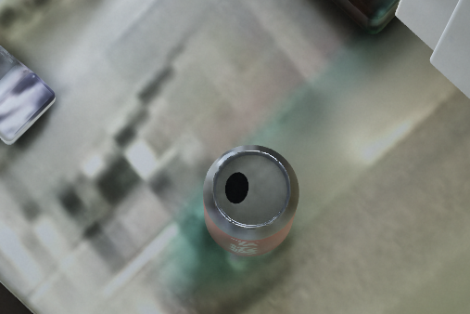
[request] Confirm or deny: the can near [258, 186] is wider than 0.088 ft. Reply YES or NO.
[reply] YES
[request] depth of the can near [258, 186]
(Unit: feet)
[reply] 4.4 ft
